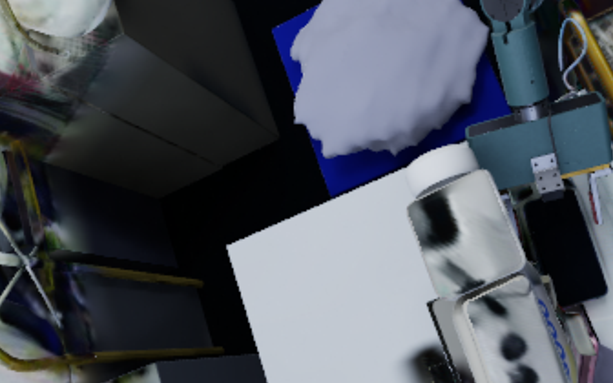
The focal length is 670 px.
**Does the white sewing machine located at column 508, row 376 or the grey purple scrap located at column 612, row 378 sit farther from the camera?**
grey purple scrap

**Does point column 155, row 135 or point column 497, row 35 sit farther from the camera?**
point column 155, row 135

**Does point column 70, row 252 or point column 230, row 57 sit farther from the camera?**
point column 230, row 57

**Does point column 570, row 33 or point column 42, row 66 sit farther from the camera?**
point column 42, row 66

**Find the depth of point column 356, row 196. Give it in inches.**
37.2

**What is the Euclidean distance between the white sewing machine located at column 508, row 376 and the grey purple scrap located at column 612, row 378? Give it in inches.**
9.2

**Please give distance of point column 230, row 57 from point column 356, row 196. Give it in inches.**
35.2

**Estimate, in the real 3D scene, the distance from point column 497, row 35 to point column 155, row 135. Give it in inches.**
40.5

